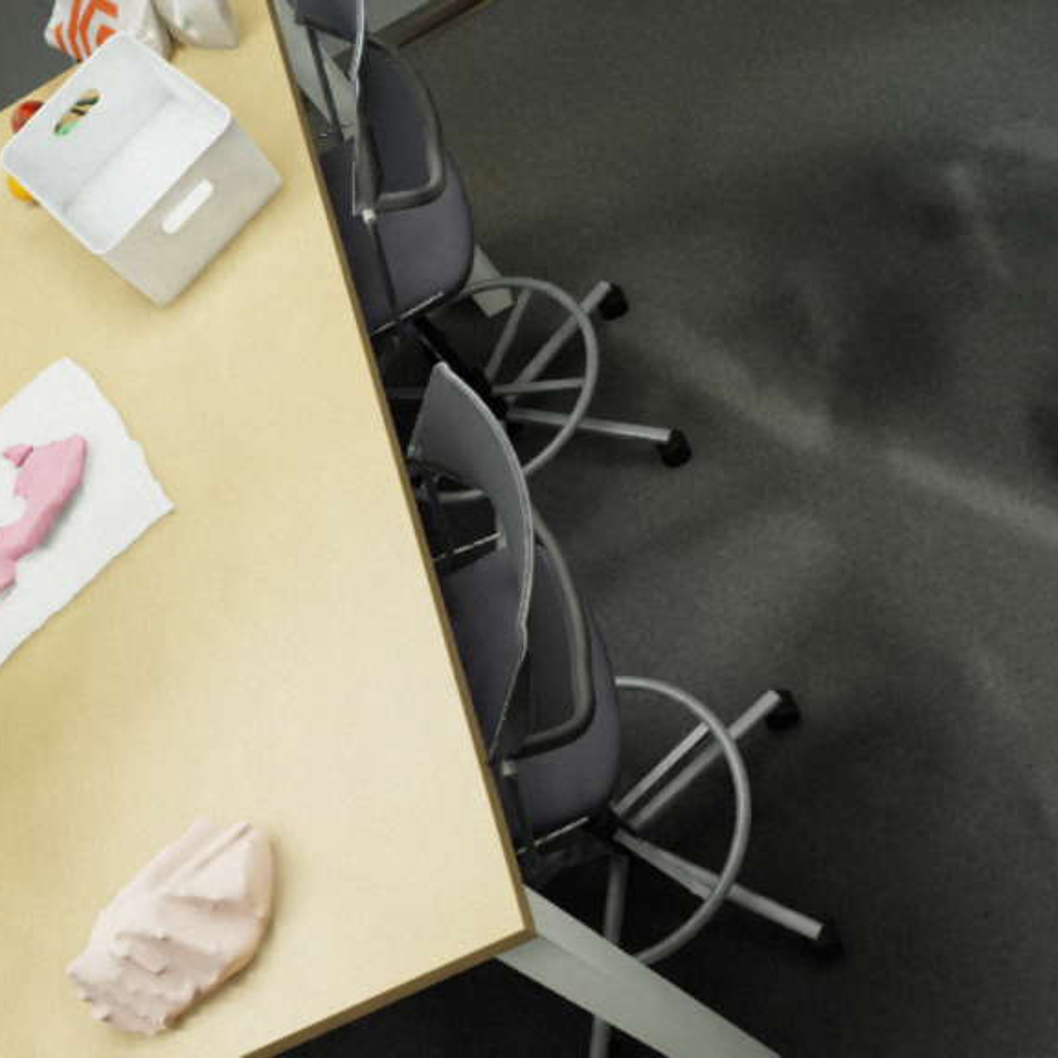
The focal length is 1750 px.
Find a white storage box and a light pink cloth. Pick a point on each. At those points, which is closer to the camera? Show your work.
White storage box: at (118, 184), depth: about 285.5 cm
Light pink cloth: at (140, 956), depth: about 203.5 cm
Compare the depths: 203.5 < 285.5
Closer to the camera: light pink cloth
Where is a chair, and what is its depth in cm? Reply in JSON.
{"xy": [406, 202], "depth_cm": 265.2}
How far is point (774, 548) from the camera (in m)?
3.18
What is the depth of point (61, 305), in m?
2.78
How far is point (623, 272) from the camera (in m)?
3.64
